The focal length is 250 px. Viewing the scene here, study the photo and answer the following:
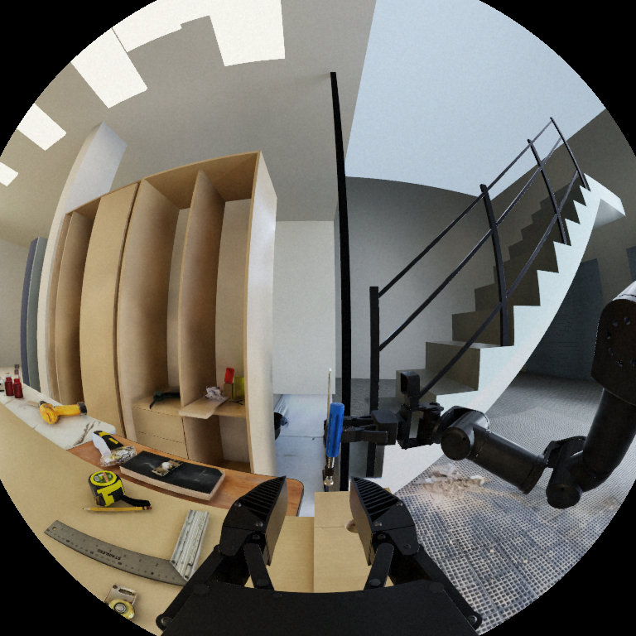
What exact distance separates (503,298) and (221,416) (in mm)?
2033

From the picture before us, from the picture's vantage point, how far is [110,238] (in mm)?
1142

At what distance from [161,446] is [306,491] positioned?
985 mm

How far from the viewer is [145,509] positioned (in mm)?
250

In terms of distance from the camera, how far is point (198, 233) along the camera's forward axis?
4.200ft

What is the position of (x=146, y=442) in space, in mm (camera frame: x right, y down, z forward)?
(-1040, 758, 1105)

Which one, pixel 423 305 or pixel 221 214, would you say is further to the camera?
pixel 221 214

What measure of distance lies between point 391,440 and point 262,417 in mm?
1005

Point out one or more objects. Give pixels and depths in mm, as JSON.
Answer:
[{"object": "black board", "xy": [190, 474], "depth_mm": 406}, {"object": "clamp", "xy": [334, 447], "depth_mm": 376}, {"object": "yellow tape measure", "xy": [113, 489], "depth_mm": 241}]

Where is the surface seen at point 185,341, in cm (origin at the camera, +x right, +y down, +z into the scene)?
(-71.0, 12.7, 118.7)

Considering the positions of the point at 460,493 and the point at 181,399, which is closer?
the point at 181,399

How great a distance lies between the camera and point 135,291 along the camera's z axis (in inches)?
48.56

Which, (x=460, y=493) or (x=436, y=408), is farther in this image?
(x=460, y=493)

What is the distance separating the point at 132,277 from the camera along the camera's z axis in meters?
1.201

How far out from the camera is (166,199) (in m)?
1.446

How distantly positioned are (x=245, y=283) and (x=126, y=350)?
0.886 m

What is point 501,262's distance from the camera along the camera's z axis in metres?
1.223

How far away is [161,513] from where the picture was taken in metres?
0.260
